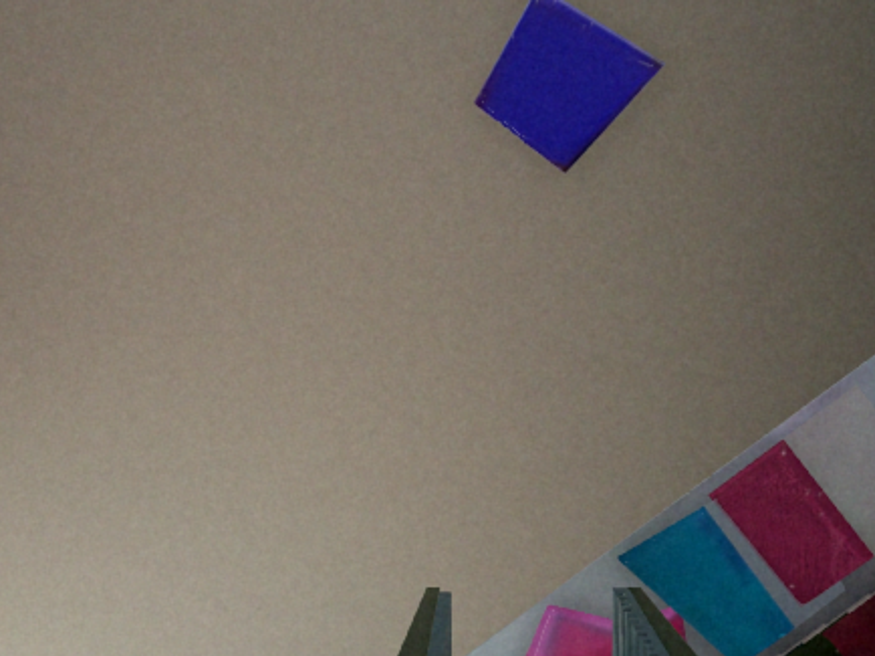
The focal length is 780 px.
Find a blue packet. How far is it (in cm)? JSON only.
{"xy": [579, 65], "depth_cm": 24.9}
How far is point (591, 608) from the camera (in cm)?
30.6
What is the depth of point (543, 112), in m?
0.253
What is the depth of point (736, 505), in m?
0.290
